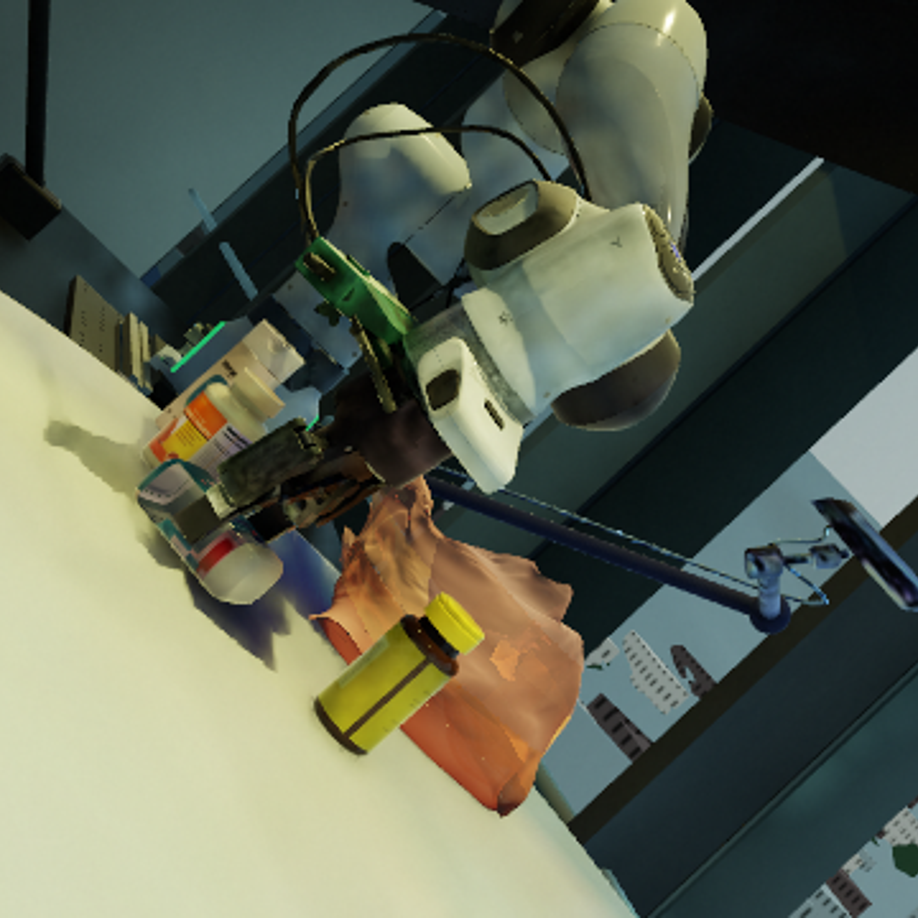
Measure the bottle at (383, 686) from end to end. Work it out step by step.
Physical span ~ 8.9 cm
Edges: (331, 734), (440, 635)
Span in the image = sqrt((440 - 331)**2 + (734 - 635)**2) = 147 px
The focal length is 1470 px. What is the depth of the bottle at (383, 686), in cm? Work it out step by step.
Distance = focal length * physical span / span in the image = 1470 * 8.9 / 147 = 89.0 cm
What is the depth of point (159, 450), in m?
1.032
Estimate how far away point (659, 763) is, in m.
2.084
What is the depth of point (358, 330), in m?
0.882
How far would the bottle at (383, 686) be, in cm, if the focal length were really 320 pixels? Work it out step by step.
Distance = focal length * physical span / span in the image = 320 * 8.9 / 147 = 19.4 cm
